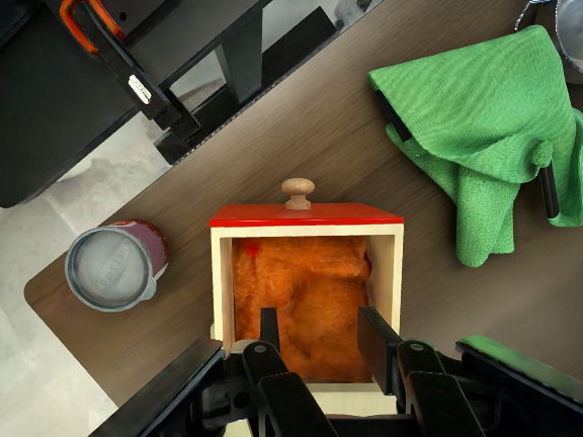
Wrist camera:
(1) The green towel at pixel (468, 97) within 30 centimeters of the fingers' ends?
[A] Yes
[B] No
Solution: A
(2) The purple can at pixel (145, 228), relative to the gripper: left side or right side?
[A] left
[B] right
Solution: A
(3) Relative to the gripper, where exactly is point (131, 332): left/right, above/below, ahead/behind?
[A] 15 centimeters right, 7 centimeters up and 14 centimeters forward
[B] 15 centimeters right, 7 centimeters down and 14 centimeters forward
[C] 15 centimeters left, 7 centimeters down and 14 centimeters forward
[D] 15 centimeters left, 7 centimeters up and 14 centimeters forward
Solution: C
(4) How far ahead, along the approach direction, is the purple can at pixel (145, 228) from the gripper fingers?
[A] 6 centimeters
[B] 3 centimeters
[C] 2 centimeters
[D] 12 centimeters
Solution: D
(5) How far forward is point (332, 288), measured from the fingertips along where the gripper points?
[A] 4 centimeters
[B] 7 centimeters
Solution: B
(6) How far apart are the fingertips and point (534, 289)?
[A] 26 centimeters
[B] 15 centimeters
[C] 8 centimeters
[D] 5 centimeters
Solution: A
(7) gripper axis vs point (332, 288): inside 1 centimeter?
[A] Yes
[B] No
Solution: B
